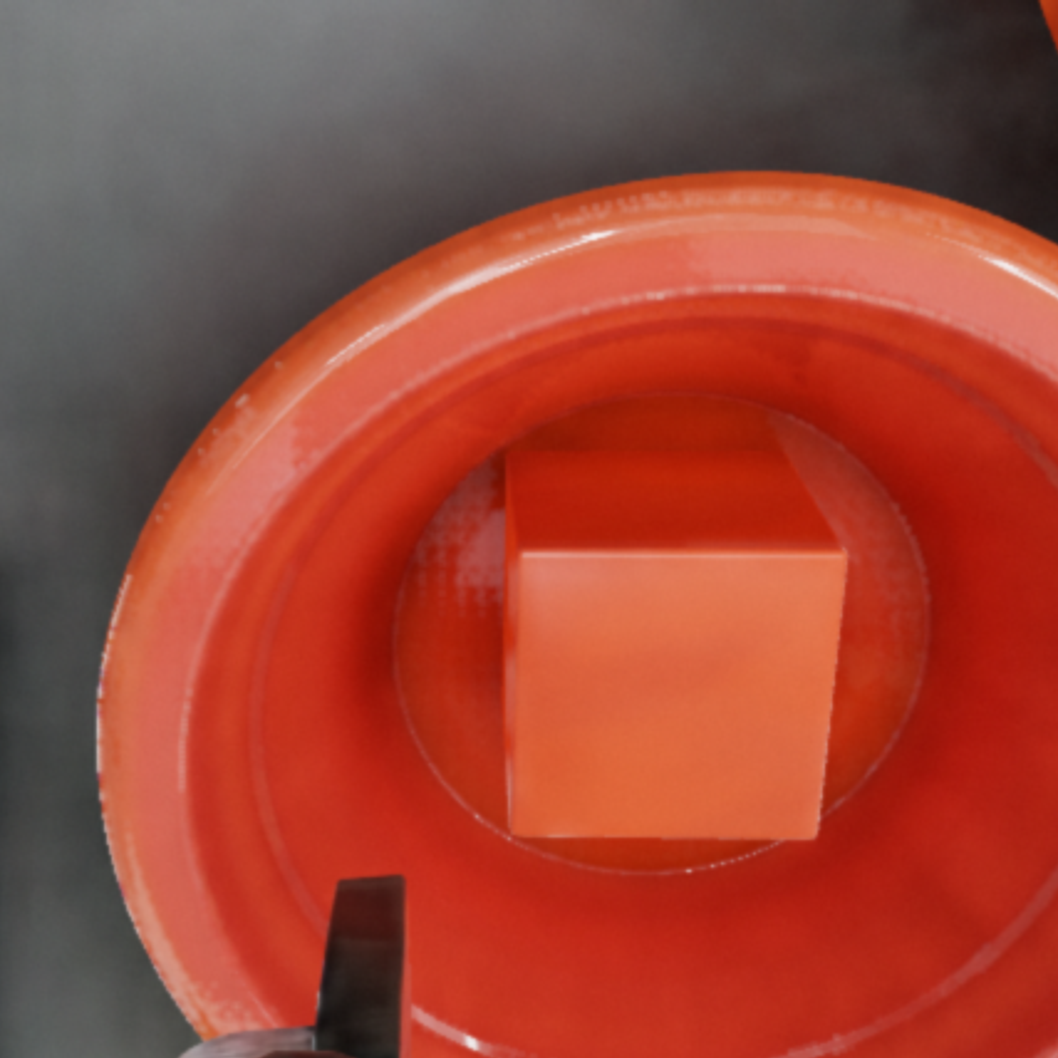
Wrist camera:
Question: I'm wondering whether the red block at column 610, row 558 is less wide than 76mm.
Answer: Yes

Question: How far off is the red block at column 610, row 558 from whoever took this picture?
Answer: Approximately 22.3cm

